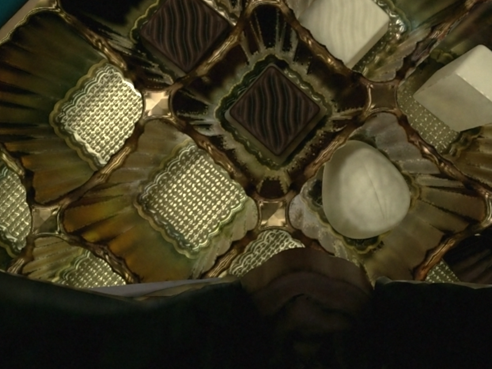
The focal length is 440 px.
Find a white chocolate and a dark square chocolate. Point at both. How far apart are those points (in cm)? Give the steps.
White chocolate: pixel (361, 209), depth ≈ 14.1 cm
Dark square chocolate: pixel (271, 117), depth ≈ 14.9 cm
Offset across the image ≈ 4.1 cm
Depth offset = 14.9 - 14.1 = 0.8 cm
Distance = √(offset across the image² + depth offset²) = √(4.1² + 0.8²) = 4.2 cm
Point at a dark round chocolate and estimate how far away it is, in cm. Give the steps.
Pixel: (336, 343)
Edges: (236, 332), (380, 332)
Size in pixels = 380 - 236 = 144 px
Real size ≈ 2.4 cm
Distance from the camera = focal length × real size / size in pixels = 440 × 2.4 / 144 = 7.3 cm
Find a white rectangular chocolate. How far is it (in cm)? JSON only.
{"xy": [473, 103], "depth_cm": 14.0}
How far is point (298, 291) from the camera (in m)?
0.073
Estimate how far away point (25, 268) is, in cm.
12.8
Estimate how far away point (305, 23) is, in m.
0.151
